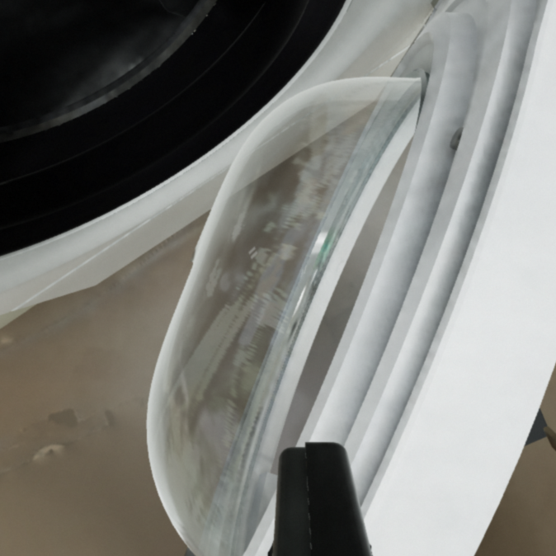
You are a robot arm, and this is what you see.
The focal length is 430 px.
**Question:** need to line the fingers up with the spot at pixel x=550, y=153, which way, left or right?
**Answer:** right

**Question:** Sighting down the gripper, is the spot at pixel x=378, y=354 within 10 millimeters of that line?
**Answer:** no

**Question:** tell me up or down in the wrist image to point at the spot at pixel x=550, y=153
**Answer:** up

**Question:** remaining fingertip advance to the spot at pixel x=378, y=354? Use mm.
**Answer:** approx. 64 millimeters

